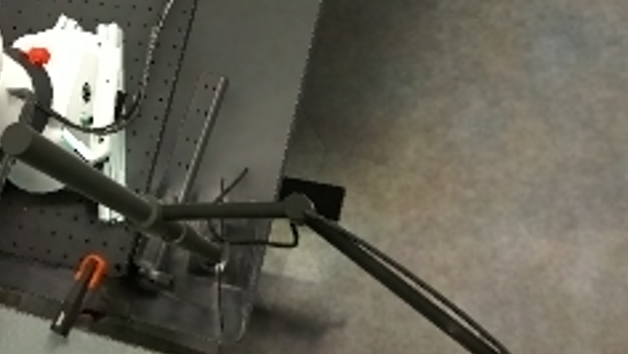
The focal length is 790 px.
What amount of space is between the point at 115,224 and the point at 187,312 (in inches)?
5.84

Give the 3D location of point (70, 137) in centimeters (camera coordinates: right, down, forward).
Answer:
(-29.2, -4.8, 91.3)

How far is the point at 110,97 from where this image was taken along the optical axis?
38.92 inches

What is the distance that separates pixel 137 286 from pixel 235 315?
13.5cm

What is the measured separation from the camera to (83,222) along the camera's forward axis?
1.00 m

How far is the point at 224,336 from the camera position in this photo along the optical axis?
37.32 inches

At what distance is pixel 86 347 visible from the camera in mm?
981

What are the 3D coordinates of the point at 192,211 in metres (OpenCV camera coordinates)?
(-0.115, 0.033, 0.731)

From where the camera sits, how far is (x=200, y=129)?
999mm

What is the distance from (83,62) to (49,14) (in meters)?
0.19

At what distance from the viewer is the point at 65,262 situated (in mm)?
991

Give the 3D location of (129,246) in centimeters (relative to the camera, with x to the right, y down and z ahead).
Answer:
(-23.7, 8.8, 98.3)

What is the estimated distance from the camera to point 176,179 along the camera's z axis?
38.83 inches

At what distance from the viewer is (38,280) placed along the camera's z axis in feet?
3.29

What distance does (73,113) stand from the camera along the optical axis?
93.0 centimetres

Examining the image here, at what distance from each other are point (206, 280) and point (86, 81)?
11.53 inches
